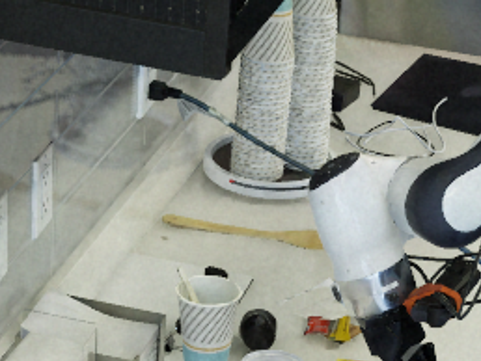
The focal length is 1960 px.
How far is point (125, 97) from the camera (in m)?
2.90
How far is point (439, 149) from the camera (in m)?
3.49
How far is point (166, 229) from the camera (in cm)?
311.0
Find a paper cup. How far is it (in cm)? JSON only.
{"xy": [213, 311], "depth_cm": 256.4}
